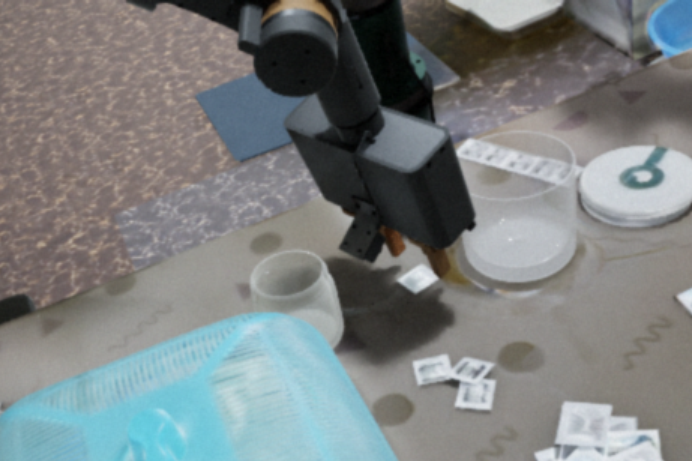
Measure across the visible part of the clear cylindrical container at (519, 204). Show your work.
Real size ≈ 12.9 cm
Edges: (514, 130), (525, 282)
Apparent size = sqrt((525 - 514)^2 + (282 - 130)^2) = 152 px
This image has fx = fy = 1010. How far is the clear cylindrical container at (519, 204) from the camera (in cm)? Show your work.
Depth = focal length * real size / apparent size = 1010 * 12.9 / 152 = 85.7 cm
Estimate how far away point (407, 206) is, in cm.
74.9
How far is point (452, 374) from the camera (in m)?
0.78
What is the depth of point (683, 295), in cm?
78.7
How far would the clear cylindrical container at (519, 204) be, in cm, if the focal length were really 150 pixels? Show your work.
Depth = focal length * real size / apparent size = 150 * 12.9 / 152 = 12.7 cm
